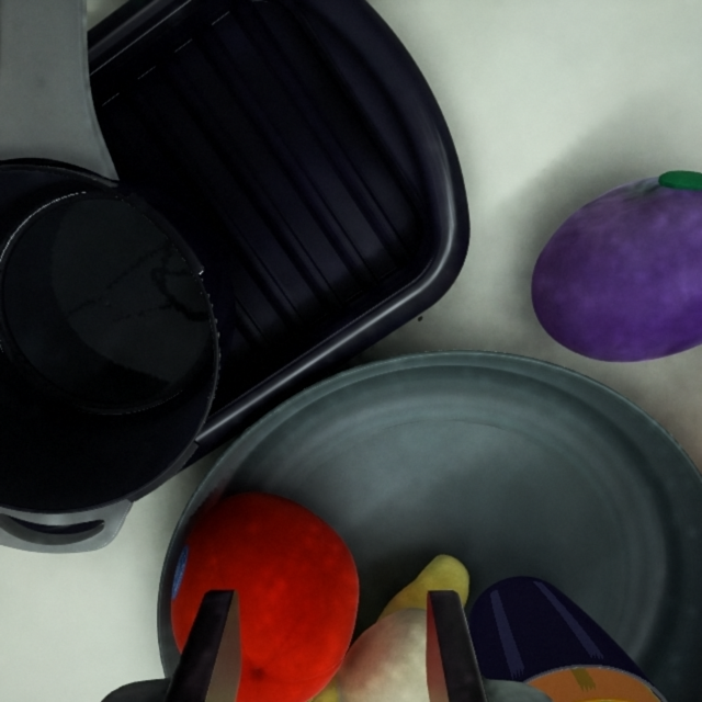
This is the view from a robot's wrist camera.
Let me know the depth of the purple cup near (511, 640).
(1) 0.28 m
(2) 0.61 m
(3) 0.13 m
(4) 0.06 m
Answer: 1
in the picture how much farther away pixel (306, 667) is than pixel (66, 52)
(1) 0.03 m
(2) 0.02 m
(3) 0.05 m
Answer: 3
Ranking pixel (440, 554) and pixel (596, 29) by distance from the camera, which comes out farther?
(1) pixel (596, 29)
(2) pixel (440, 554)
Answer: 2
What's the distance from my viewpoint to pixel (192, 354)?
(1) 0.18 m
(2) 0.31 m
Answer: 2
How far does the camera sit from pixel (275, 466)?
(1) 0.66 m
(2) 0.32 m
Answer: 2
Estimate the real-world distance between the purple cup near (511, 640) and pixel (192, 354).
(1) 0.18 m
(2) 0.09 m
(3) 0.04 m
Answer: 1
